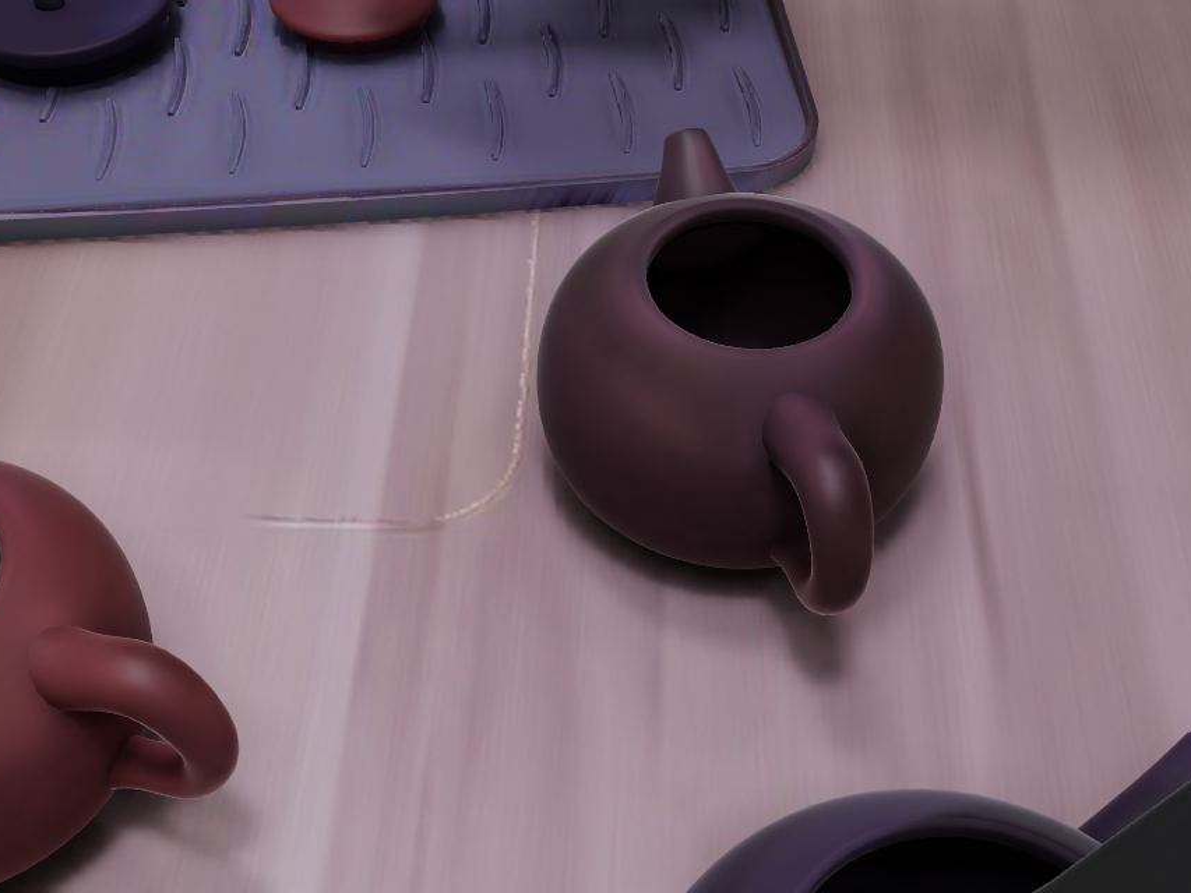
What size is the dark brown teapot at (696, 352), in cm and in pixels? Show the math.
True size ≈ 7.8 cm
Endpoints: (568, 272), (910, 487)
Apparent size = √((910 - 568)² + (487 - 272)²) = 404 px
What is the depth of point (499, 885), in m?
0.313
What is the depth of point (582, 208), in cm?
43.4
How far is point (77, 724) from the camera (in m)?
0.292
